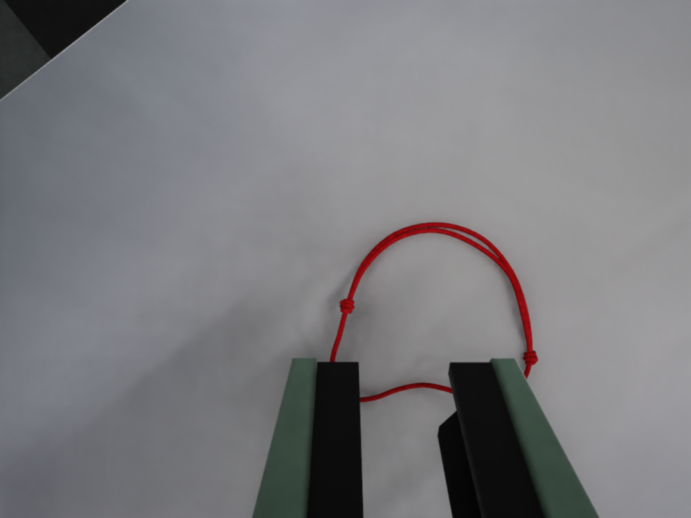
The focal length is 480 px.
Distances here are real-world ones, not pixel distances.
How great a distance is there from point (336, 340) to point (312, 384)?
1.55 inches

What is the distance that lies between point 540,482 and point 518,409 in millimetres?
12

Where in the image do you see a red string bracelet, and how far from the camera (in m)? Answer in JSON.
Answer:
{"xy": [530, 355], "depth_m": 0.131}

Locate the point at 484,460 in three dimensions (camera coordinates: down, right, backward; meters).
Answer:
(0.030, 0.020, -0.071)

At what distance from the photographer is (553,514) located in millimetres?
64

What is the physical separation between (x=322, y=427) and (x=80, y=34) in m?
0.43

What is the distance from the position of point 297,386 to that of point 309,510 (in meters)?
0.02

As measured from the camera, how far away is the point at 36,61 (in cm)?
75.3

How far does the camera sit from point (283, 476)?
68mm

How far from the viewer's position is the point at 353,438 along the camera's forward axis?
2.93 inches

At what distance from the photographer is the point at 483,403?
8.0 centimetres

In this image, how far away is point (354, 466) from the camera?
7.0 centimetres

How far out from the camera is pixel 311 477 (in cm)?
6.9

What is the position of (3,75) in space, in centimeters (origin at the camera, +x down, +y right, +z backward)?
(-28.7, -53.4, -75.4)

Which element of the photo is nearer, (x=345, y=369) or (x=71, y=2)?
(x=345, y=369)

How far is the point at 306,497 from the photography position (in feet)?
0.22

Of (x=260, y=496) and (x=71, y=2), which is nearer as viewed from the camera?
(x=260, y=496)
